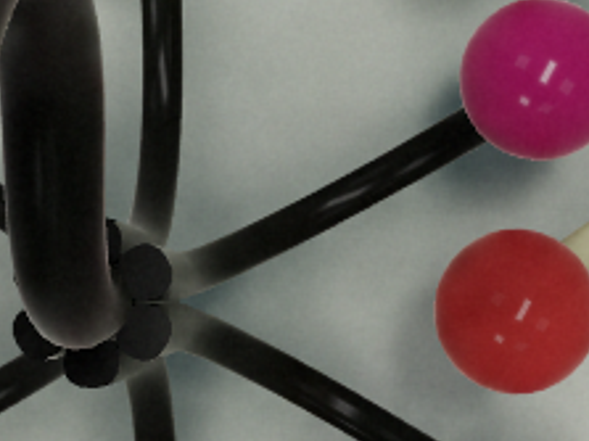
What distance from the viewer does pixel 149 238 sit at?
18.9 cm

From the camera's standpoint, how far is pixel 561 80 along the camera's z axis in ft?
0.590

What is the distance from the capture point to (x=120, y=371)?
6.49 inches

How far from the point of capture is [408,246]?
0.730 ft

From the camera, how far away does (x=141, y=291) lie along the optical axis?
16.4 centimetres

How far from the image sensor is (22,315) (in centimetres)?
16.4

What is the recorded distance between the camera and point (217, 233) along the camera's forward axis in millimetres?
224

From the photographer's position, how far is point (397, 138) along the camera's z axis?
22.3 cm

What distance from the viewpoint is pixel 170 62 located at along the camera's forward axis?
220mm
